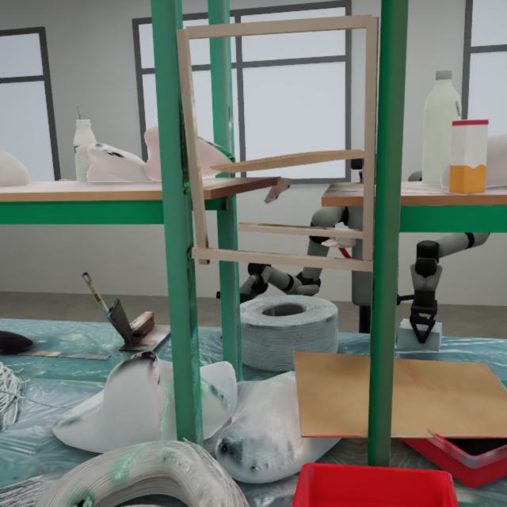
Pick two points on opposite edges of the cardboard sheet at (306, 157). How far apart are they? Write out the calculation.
Actual size ≈ 25.8 cm
Endpoints: (213, 169), (364, 151)
Size in the image = √((364 − 213)² + (169 − 151)²) = 152 px
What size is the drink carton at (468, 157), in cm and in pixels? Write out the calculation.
Actual size ≈ 12.1 cm
Endpoints: (467, 193), (470, 119)
Size in the image = √((470 − 467)² + (193 − 119)²) = 74 px
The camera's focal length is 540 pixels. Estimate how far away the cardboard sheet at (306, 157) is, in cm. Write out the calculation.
Depth = focal length × actual size ÷ size in the image = 540 × 25.8 ÷ 152 = 91.7 cm
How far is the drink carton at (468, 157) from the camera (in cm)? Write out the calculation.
Depth = focal length × actual size ÷ size in the image = 540 × 12.1 ÷ 74 = 88.3 cm
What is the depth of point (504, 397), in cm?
114.4
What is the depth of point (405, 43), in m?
0.81
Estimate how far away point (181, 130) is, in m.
0.90
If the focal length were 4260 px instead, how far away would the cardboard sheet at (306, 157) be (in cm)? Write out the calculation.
Depth = focal length × actual size ÷ size in the image = 4260 × 25.8 ÷ 152 = 723.1 cm
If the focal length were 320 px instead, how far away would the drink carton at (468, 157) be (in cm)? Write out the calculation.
Depth = focal length × actual size ÷ size in the image = 320 × 12.1 ÷ 74 = 52.3 cm
